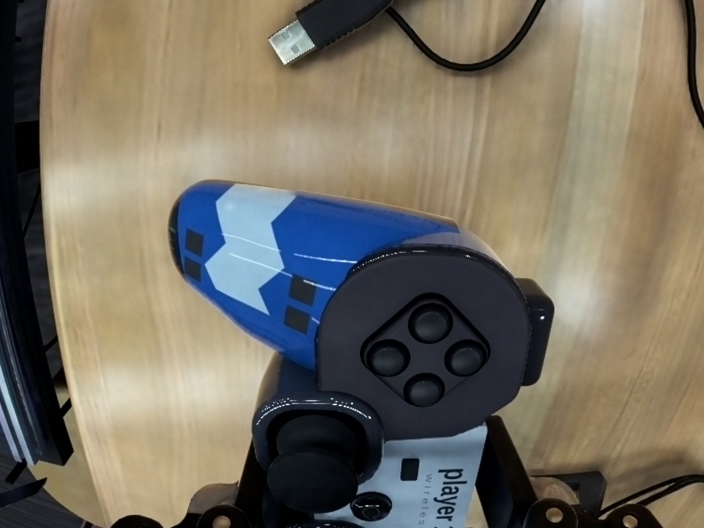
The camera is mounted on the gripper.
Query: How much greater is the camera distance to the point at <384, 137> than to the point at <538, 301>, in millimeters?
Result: approximately 67 millimeters
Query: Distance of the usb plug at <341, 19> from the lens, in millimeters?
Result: approximately 138 millimeters
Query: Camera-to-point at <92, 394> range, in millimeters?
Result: approximately 200 millimeters
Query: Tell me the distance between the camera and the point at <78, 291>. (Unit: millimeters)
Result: approximately 182 millimeters
